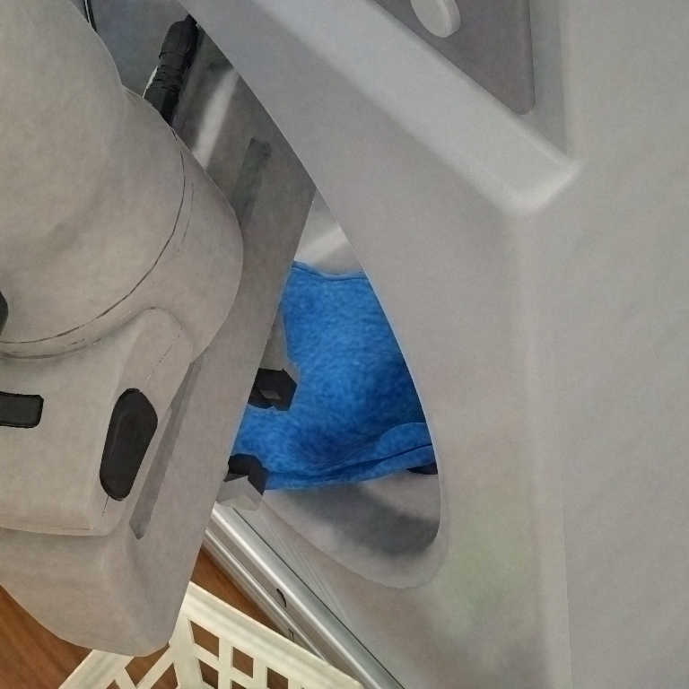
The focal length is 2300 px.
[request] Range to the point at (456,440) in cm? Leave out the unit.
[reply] 67.6
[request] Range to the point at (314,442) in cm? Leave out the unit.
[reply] 85.0
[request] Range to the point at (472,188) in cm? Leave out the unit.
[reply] 56.9
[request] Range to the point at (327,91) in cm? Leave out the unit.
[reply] 61.2
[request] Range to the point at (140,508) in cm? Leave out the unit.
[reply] 72.2
